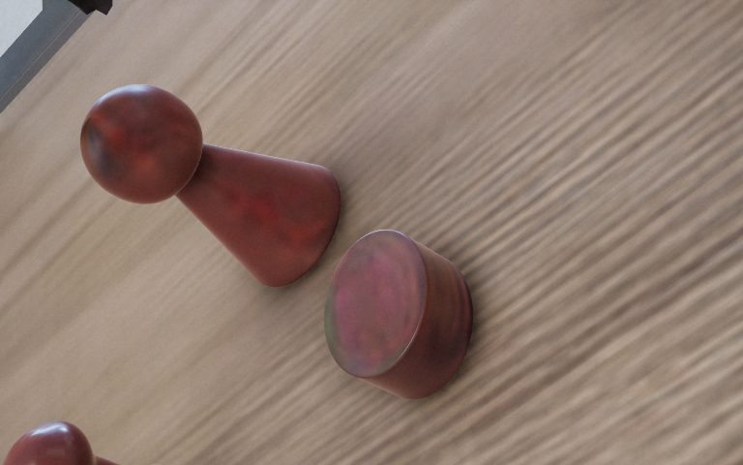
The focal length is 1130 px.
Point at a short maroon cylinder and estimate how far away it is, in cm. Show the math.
Location: (414, 345)
Edge pixels: (369, 383), (428, 249)
Span in the image = √((428 − 369)² + (383 − 249)²) = 146 px
Real span ≈ 3.5 cm
Distance = focal length × real span ÷ span in the image = 1130 × 3.5 ÷ 146 = 27.1 cm
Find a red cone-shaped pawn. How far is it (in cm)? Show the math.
Location: (294, 215)
Edge pixels: (84, 121), (329, 244)
Span in the image = √((329 − 84)² + (244 − 121)²) = 274 px
Real span ≈ 7.6 cm
Distance = focal length × real span ÷ span in the image = 1130 × 7.6 ÷ 274 = 31.3 cm
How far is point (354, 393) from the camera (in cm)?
29.1
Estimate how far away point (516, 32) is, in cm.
30.3
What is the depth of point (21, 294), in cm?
44.6
